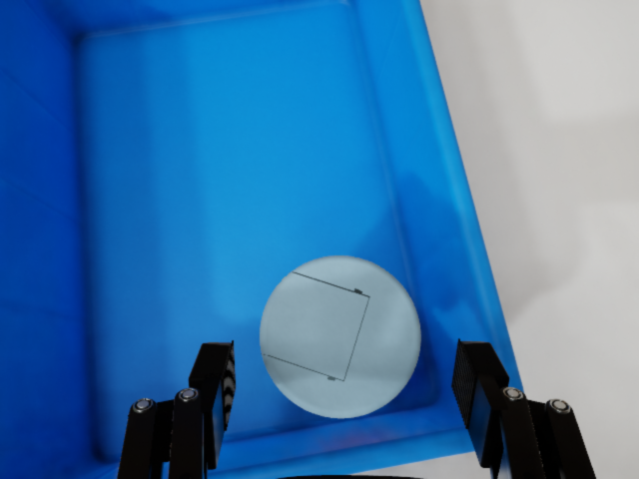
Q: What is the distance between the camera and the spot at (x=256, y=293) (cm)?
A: 24.8 centimeters
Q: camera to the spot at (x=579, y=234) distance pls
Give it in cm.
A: 26.1 centimeters
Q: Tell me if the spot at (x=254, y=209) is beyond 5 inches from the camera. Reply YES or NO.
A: YES
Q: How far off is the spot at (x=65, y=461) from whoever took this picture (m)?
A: 0.206 meters
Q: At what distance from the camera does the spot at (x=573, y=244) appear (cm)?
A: 26.0 centimeters
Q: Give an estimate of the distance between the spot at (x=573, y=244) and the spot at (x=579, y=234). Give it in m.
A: 0.007 meters
